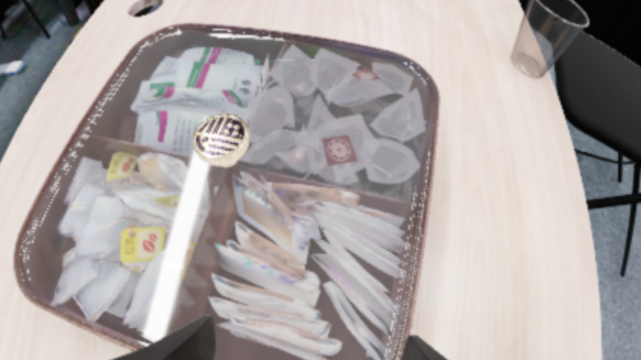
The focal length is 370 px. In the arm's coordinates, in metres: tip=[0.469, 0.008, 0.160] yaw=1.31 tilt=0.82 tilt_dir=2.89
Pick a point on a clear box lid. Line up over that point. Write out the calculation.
Clear box lid: at (304, 213)
Spot straight below the gripper: (307, 356)
Error right in the image ≈ -0.009 m
Error up in the image ≈ 0.080 m
Image right, in the arm's axes = (cos(yaw), sin(yaw)) = (cos(1.31), sin(1.31)) = (0.258, 0.966)
Image up, in the arm's axes = (-sin(yaw), cos(yaw)) = (-0.966, 0.258)
Move = error right × image right + error up × image up = -0.009 × (0.258, 0.966) + 0.080 × (-0.966, 0.258) = (-0.080, 0.012) m
Goal = tip + move = (0.469, 0.008) + (-0.080, 0.012) = (0.389, 0.020) m
Distance to move = √((-0.080)² + 0.012²) = 0.081 m
Lined up before moving (within 0.02 m)? 0.081 ≥ 0.02, so no
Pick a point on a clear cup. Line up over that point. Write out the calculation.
Clear cup: at (541, 20)
Spot straight below the gripper: (307, 356)
Error right in the image ≈ 0.206 m
Error up in the image ≈ 0.311 m
Image right, in the arm's axes = (cos(yaw), sin(yaw)) = (cos(1.31), sin(1.31)) = (0.258, 0.966)
Image up, in the arm's axes = (-sin(yaw), cos(yaw)) = (-0.966, 0.258)
Move = error right × image right + error up × image up = 0.206 × (0.258, 0.966) + 0.311 × (-0.966, 0.258) = (-0.247, 0.279) m
Goal = tip + move = (0.469, 0.008) + (-0.247, 0.279) = (0.222, 0.287) m
Distance to move = √((-0.247)² + 0.279²) = 0.373 m
Lined up before moving (within 0.02 m)? 0.373 ≥ 0.02, so no
